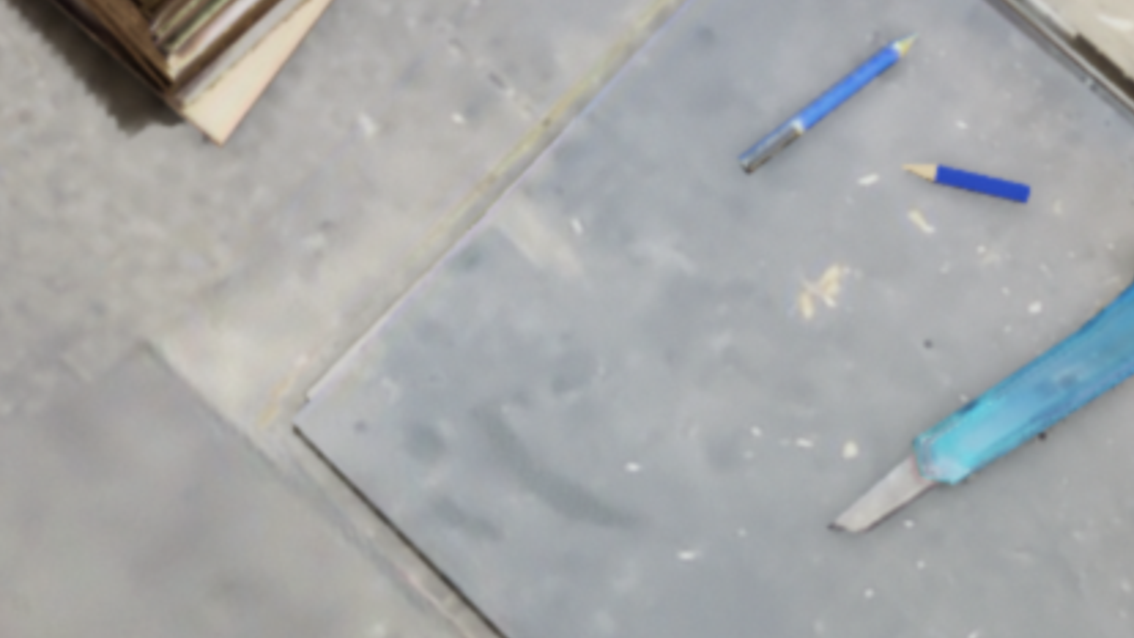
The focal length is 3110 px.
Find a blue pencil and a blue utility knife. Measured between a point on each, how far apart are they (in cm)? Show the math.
Blue pencil: pixel (773, 143), depth ≈ 127.2 cm
Blue utility knife: pixel (990, 417), depth ≈ 124.6 cm
Offset across the image ≈ 13.8 cm
Depth offset = 127.2 - 124.6 = 2.6 cm
Total distance = sqrt(offset across the image^2 + depth offset^2) = sqrt(13.8^2 + 2.6^2) = 14.0 cm
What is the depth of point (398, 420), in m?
1.266
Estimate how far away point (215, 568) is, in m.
1.271
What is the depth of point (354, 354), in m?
1.270
